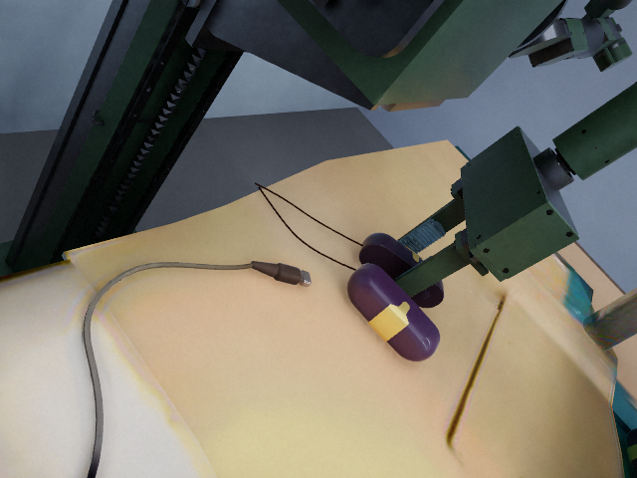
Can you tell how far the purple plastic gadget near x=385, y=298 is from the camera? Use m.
0.438 m.
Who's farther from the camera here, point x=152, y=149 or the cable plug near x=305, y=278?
Point x=152, y=149.
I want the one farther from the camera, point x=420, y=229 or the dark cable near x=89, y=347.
Point x=420, y=229.
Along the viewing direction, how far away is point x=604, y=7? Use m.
0.929 m.
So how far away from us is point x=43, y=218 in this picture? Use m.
0.804 m.
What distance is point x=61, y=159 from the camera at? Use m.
0.741 m.
